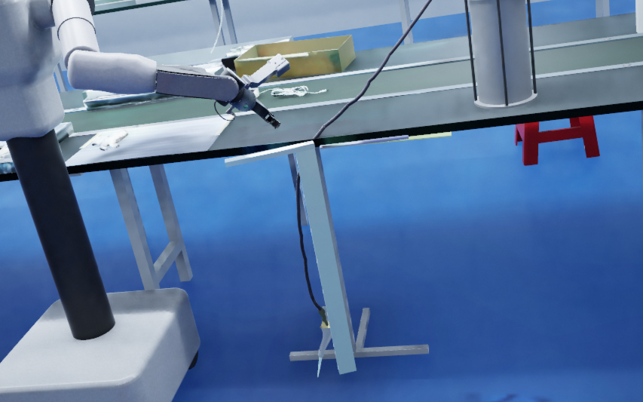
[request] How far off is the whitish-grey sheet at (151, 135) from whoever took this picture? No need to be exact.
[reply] 2.5 m
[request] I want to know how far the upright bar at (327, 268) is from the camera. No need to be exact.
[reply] 2.3 m
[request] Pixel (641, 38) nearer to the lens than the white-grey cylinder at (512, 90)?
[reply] no
